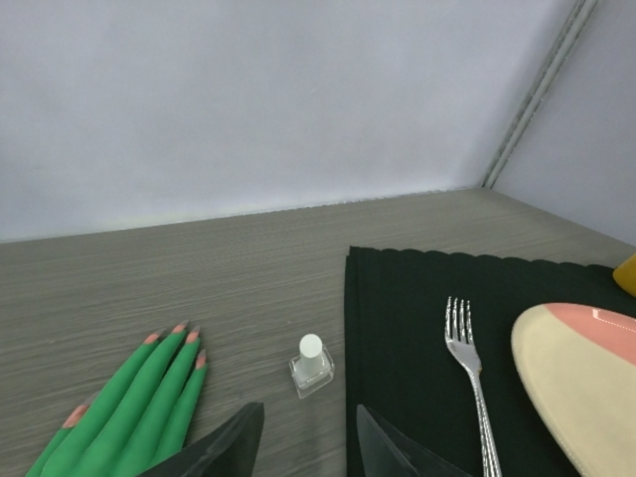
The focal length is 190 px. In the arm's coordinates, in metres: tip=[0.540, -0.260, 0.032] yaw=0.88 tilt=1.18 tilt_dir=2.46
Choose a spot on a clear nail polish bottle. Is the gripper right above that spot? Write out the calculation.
Clear nail polish bottle: at (307, 383)
Spot straight below the gripper: (313, 429)
Error right in the picture: about -0.005 m
Error up in the picture: about 0.020 m
Picture right, in the arm's axes = (cos(yaw), sin(yaw)) = (cos(0.88), sin(0.88)) = (0.637, 0.771)
Picture up, in the arm's axes = (-sin(yaw), cos(yaw)) = (-0.771, 0.637)
Move = error right * picture right + error up * picture up = -0.005 * (0.637, 0.771) + 0.020 * (-0.771, 0.637) = (-0.019, 0.009) m
Goal = tip + move = (0.540, -0.260) + (-0.019, 0.009) = (0.521, -0.251) m
Length of the move = sqrt((-0.019)^2 + 0.009^2) = 0.021 m
Lined up (within 0.02 m)? 0.021 >= 0.02, so no
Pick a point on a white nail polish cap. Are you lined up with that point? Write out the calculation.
White nail polish cap: at (312, 363)
Spot straight below the gripper: (313, 429)
Error right in the picture: about -0.001 m
Error up in the picture: about 0.025 m
Picture right, in the arm's axes = (cos(yaw), sin(yaw)) = (cos(0.88), sin(0.88)) = (0.637, 0.771)
Picture up, in the arm's axes = (-sin(yaw), cos(yaw)) = (-0.771, 0.637)
Move = error right * picture right + error up * picture up = -0.001 * (0.637, 0.771) + 0.025 * (-0.771, 0.637) = (-0.020, 0.015) m
Goal = tip + move = (0.540, -0.260) + (-0.020, 0.015) = (0.520, -0.245) m
Length of the move = sqrt((-0.020)^2 + 0.015^2) = 0.025 m
Lined up (within 0.02 m)? 0.025 >= 0.02, so no
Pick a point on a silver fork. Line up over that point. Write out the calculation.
Silver fork: at (492, 470)
Spot straight below the gripper: (313, 429)
Error right in the picture: about 0.112 m
Error up in the picture: about -0.020 m
Picture right, in the arm's axes = (cos(yaw), sin(yaw)) = (cos(0.88), sin(0.88)) = (0.637, 0.771)
Picture up, in the arm's axes = (-sin(yaw), cos(yaw)) = (-0.771, 0.637)
Move = error right * picture right + error up * picture up = 0.112 * (0.637, 0.771) + (-0.020) * (-0.771, 0.637) = (0.087, 0.074) m
Goal = tip + move = (0.540, -0.260) + (0.087, 0.074) = (0.627, -0.186) m
Length of the move = sqrt(0.087^2 + 0.074^2) = 0.114 m
Lined up to begin with (within 0.02 m)? 0.114 >= 0.02, so no
